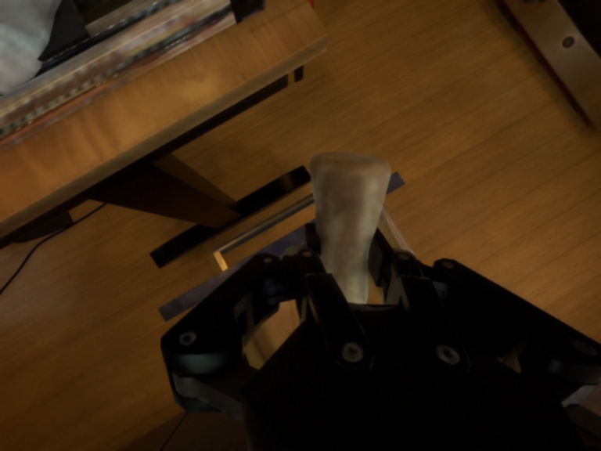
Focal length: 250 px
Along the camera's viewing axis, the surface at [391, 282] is 114 millimetres out.
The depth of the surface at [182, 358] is 70 millimetres.
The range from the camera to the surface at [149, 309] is 983 millimetres.
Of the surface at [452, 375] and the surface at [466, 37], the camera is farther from the surface at [466, 37].
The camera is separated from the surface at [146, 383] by 957 millimetres.
